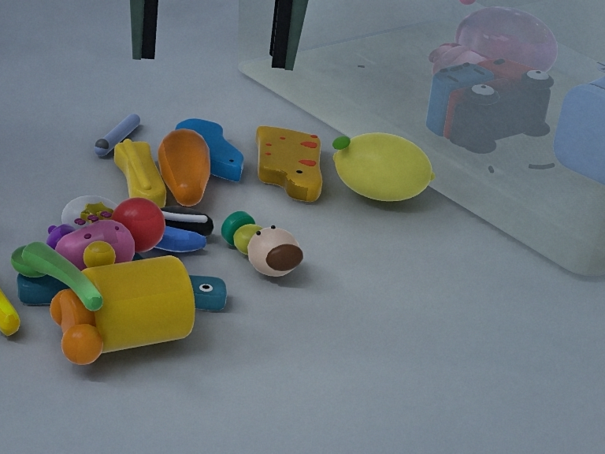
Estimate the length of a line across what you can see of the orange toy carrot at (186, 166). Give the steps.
Actual span ≈ 3.0 cm
Edge pixels: (160, 169), (210, 165)
Apparent span = √((210 - 160)² + (169 - 165)²) = 50 px
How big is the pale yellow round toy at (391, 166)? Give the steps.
Actual span ≈ 5.8 cm
Edge pixels: (335, 166), (431, 166)
Apparent span = 431 - 335 = 96 px
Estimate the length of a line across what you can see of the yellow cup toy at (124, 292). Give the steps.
Actual span ≈ 7.0 cm
Edge pixels: (50, 313), (188, 276)
Apparent span = √((188 - 50)² + (313 - 276)²) = 143 px
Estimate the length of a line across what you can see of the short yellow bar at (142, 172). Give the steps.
Actual span ≈ 1.9 cm
Edge pixels: (126, 179), (156, 168)
Apparent span = √((156 - 126)² + (179 - 168)²) = 32 px
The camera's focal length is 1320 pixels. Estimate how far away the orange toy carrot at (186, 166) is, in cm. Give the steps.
Distance = focal length · actual span / apparent span = 1320 · 3.0 / 50 = 79.2 cm
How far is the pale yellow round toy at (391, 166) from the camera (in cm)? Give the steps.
Distance = focal length · actual span / apparent span = 1320 · 5.8 / 96 = 79.8 cm
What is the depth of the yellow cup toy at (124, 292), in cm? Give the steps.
Distance = focal length · actual span / apparent span = 1320 · 7.0 / 143 = 64.6 cm
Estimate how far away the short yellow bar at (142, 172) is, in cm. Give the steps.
Distance = focal length · actual span / apparent span = 1320 · 1.9 / 32 = 78.4 cm
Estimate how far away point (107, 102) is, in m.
0.893
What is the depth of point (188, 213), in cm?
74.2
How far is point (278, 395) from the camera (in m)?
0.635
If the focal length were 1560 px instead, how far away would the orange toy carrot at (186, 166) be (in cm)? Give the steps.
Distance = focal length · actual span / apparent span = 1560 · 3.0 / 50 = 93.6 cm
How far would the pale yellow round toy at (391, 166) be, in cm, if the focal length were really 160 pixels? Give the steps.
Distance = focal length · actual span / apparent span = 160 · 5.8 / 96 = 9.7 cm
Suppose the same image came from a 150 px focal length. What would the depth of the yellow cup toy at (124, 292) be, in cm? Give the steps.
Distance = focal length · actual span / apparent span = 150 · 7.0 / 143 = 7.3 cm
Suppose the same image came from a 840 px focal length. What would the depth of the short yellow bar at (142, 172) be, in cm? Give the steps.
Distance = focal length · actual span / apparent span = 840 · 1.9 / 32 = 49.9 cm
